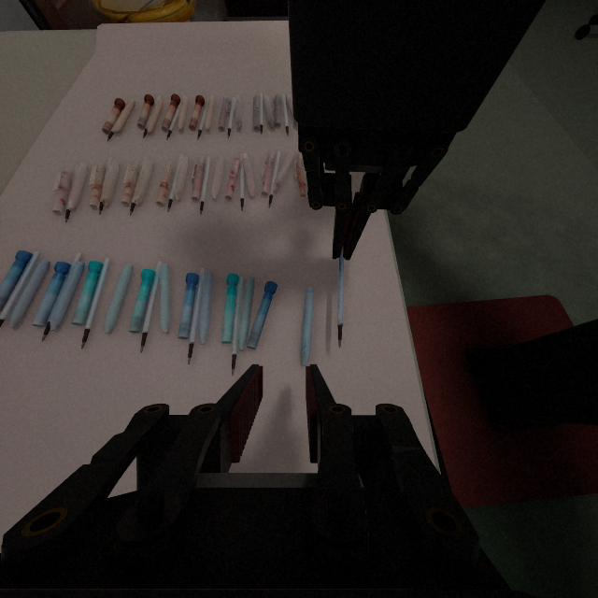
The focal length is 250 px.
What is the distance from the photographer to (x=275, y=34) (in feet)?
1.73

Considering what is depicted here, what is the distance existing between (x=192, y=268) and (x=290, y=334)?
5.62 inches

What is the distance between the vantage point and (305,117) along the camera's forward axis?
0.13 m

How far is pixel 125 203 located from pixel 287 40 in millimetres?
497

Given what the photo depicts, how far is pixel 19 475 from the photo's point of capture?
8.37 inches

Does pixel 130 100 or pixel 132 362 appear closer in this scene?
pixel 132 362

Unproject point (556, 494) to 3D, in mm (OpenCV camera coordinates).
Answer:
(562, 427, 540)

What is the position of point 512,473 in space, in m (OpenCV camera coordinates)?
(0.480, 0.392, 0.556)

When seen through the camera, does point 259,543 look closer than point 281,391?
Yes

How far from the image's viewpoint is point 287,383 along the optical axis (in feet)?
0.79

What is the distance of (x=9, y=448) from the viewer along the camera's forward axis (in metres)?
0.22

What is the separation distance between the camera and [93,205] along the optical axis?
0.33m

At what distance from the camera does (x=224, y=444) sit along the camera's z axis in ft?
0.30

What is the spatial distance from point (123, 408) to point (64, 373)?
76mm

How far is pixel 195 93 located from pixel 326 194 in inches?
17.29

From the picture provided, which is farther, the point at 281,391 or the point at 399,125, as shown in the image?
the point at 281,391

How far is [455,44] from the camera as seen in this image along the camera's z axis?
0.320 ft
